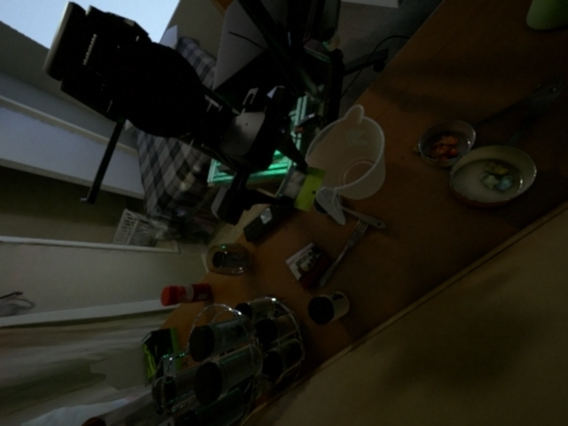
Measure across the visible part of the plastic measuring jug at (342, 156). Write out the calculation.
True span: about 15.7 cm
Opposite edges: (319, 133), (377, 191)
Span in pixels = sqrt((377 - 319)^2 + (191 - 133)^2) = 82 px
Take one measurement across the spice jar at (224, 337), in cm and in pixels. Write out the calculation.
True span: about 4.4 cm
Opposite edges: (219, 321), (228, 350)
Span in pixels = sqrt((228 - 219)^2 + (350 - 321)^2) = 30 px
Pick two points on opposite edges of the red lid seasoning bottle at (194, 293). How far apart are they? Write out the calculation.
True span: about 9.6 cm
Opposite edges: (180, 294), (212, 292)
Span in pixels = sqrt((212 - 180)^2 + (294 - 292)^2) = 32 px
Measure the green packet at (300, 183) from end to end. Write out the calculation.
True span: about 6.3 cm
Opposite edges: (291, 205), (308, 166)
Span in pixels = sqrt((308 - 291)^2 + (205 - 166)^2) = 43 px
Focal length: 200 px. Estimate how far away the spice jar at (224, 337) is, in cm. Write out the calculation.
Distance = focal length * true span / span in pixels = 200 * 4.4 / 30 = 29.3 cm
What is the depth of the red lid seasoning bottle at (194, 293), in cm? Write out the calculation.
Distance = focal length * true span / span in pixels = 200 * 9.6 / 32 = 60.0 cm
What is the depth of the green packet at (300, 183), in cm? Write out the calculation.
Distance = focal length * true span / span in pixels = 200 * 6.3 / 43 = 29.3 cm
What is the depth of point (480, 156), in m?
0.307
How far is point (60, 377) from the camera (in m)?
0.810
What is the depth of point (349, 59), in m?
1.617
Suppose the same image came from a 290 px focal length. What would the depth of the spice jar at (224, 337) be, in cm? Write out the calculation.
Distance = focal length * true span / span in pixels = 290 * 4.4 / 30 = 42.5 cm
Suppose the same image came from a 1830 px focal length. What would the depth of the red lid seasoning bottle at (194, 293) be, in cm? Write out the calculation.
Distance = focal length * true span / span in pixels = 1830 * 9.6 / 32 = 549.0 cm
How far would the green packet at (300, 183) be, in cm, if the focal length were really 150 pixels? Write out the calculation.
Distance = focal length * true span / span in pixels = 150 * 6.3 / 43 = 22.0 cm
